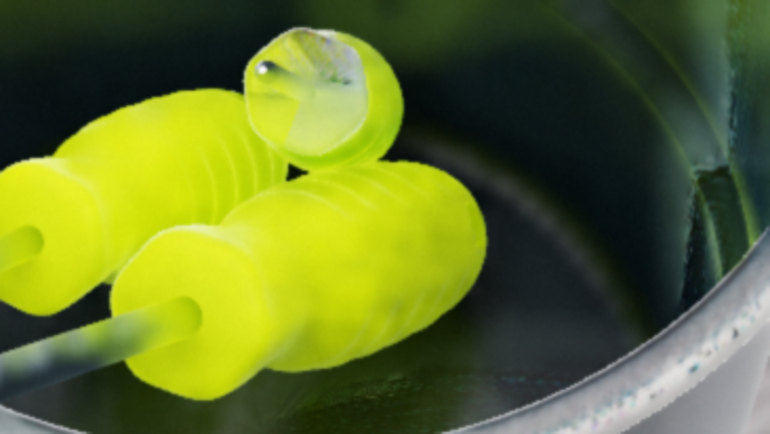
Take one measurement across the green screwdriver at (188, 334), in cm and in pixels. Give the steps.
Real size ~ 2.4 cm
Edge pixels: (155, 234), (211, 400)
Size in the image = sqrt((211 - 155)**2 + (400 - 234)**2) = 175 px
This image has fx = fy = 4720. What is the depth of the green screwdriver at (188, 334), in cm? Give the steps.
Depth = focal length * real size / size in the image = 4720 * 2.4 / 175 = 64.7 cm
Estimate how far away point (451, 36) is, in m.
0.733
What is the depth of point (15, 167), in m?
0.663
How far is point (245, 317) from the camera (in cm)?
64.0
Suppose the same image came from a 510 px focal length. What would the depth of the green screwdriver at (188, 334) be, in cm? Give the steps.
Depth = focal length * real size / size in the image = 510 * 2.4 / 175 = 7.0 cm
